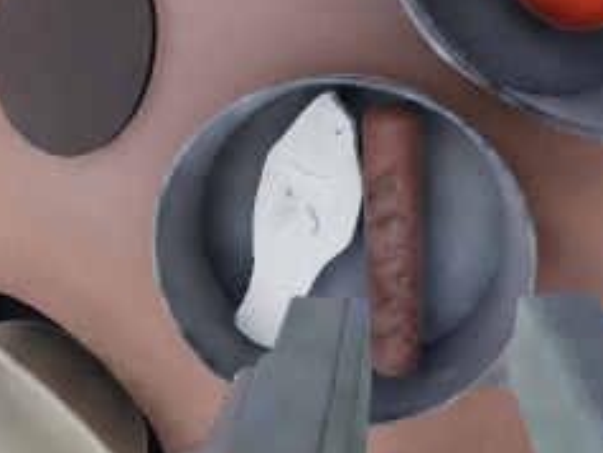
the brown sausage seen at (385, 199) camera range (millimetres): 142
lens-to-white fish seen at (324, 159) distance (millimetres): 148
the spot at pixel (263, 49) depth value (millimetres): 158
